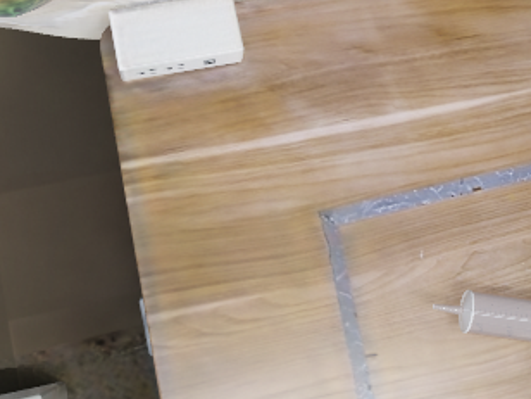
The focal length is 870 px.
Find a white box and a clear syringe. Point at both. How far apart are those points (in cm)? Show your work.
White box: pixel (187, 25), depth ≈ 98.0 cm
Clear syringe: pixel (499, 306), depth ≈ 95.0 cm
Gap across the image ≈ 46.3 cm
Depth gap = 98.0 - 95.0 = 3.0 cm
Straight-line distance = √(gap across the image² + depth gap²) = √(46.3² + 3.0²) = 46.4 cm
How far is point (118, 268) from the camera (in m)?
1.793
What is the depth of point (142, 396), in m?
1.751
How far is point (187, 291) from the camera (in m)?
0.967
